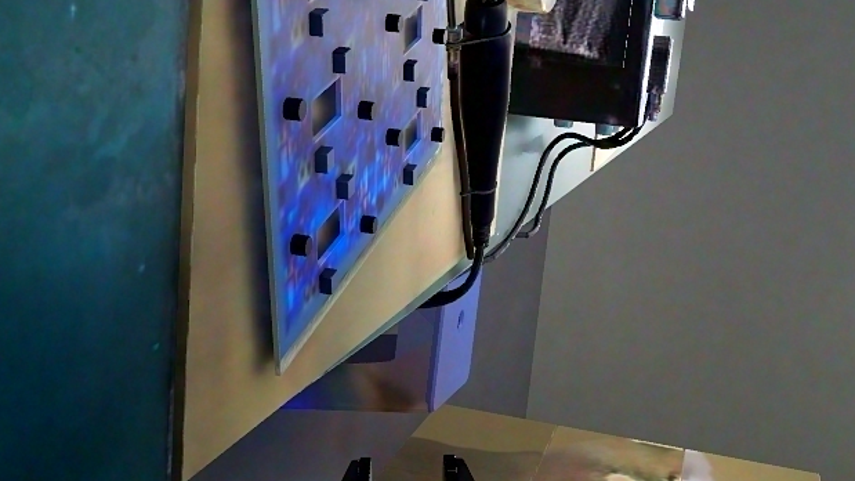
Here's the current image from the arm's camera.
**Question:** How far must the arm move sideways so the gripper is aligned with the black cable at (481,249)?
A. left by 1.5 inches
B. right by 1.5 inches
**Answer:** B

**Question:** Along the approach direction, how far must the gripper still advance to reach the black cable at (481,249)?
A. 25.7 inches
B. 13.0 inches
**Answer:** B

**Question:** Checking alignment with the black soldering iron at (489,54): does the arm go left or right?
A. right
B. left
**Answer:** A

**Question:** The gripper needs to line up with the surface at (453,208); what side-to-side move does that take?
A. left by 0.9 inches
B. right by 0.9 inches
**Answer:** B

